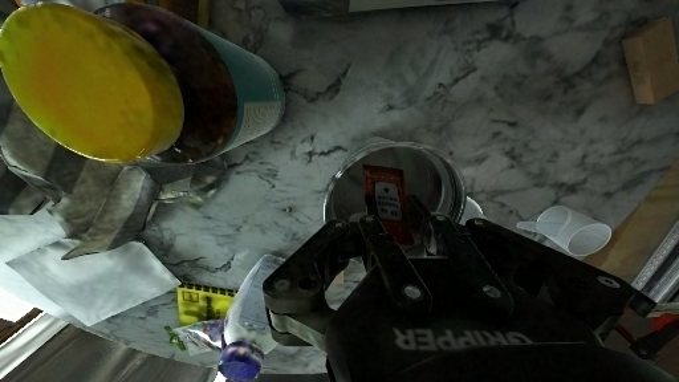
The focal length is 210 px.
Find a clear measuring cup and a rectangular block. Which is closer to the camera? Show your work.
Clear measuring cup: pixel (586, 231), depth: about 26.8 cm
Rectangular block: pixel (654, 44), depth: about 19.4 cm
Depths: 19.4 < 26.8
Answer: rectangular block
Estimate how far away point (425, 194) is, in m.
0.18
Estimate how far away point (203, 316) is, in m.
0.36
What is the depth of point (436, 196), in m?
0.17
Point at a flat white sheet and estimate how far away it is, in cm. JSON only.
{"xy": [122, 275], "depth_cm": 31.1}
